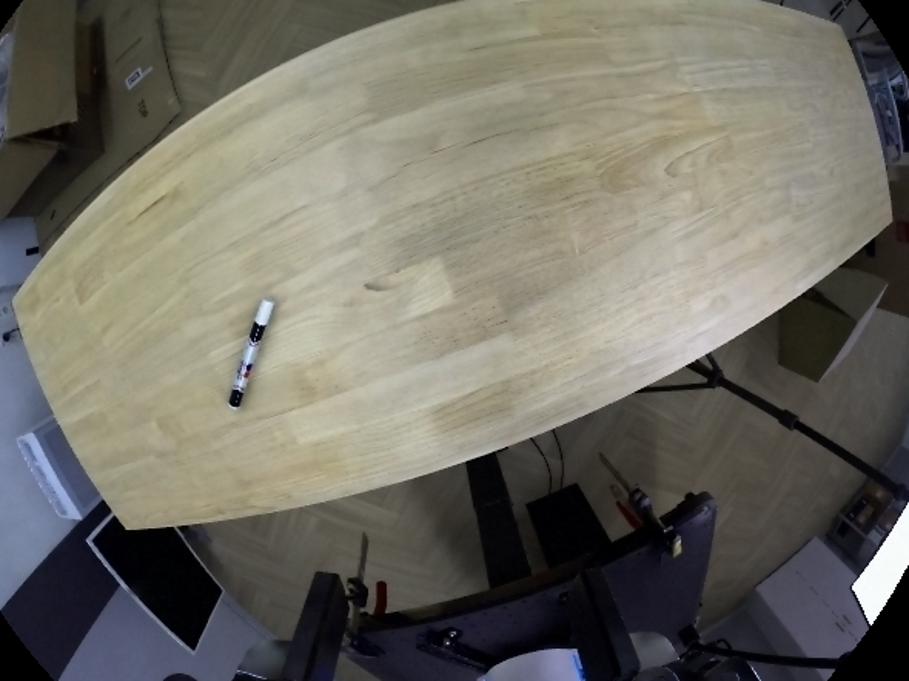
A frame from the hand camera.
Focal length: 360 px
[request] Is pixel (x=256, y=478) less than 200 mm from where the fingers end?
[a] Yes
[b] No
[reply] b
[request] Which way to pixel (x=214, y=288) from the tool tip, left or right?
[a] left
[b] right
[reply] a
[request] Find the gripper displacement, left-right and up-down in the camera view, that aligns it with pixel (x=288, y=102).
[a] left: 167 mm, then down: 243 mm
[b] right: 167 mm, then down: 243 mm
[c] right: 167 mm, then up: 243 mm
[d] left: 167 mm, then up: 243 mm
[reply] d
[request] Determine the axial distance between the fingertips and pixel (x=288, y=102).
[a] 78 mm
[b] 152 mm
[c] 579 mm
[d] 297 mm
[reply] d
[request] Does the TCP fall short of pixel (x=214, y=288) after 400 mm along its heading?
[a] No
[b] Yes
[reply] a
[request] From what the wrist cam shows, up or down to be dead-on pixel (x=214, y=288)?
[a] down
[b] up
[reply] b
